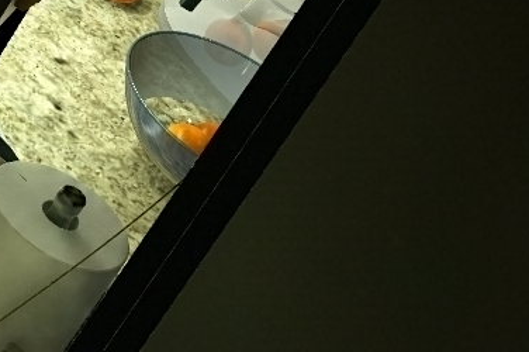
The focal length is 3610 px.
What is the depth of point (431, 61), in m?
3.197
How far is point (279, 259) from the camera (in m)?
3.313
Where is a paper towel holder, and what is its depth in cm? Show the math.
Pixel: (62, 216)
Edge pixels: (54, 223), (77, 188)
Size in pixels = √((77 − 54)² + (223 − 188)²) = 42 px
Actual size ≈ 4.2 cm
Depth = focal length × actual size / size in pixels = 3610 × 4.2 / 42 = 361.0 cm
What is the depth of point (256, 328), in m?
3.345
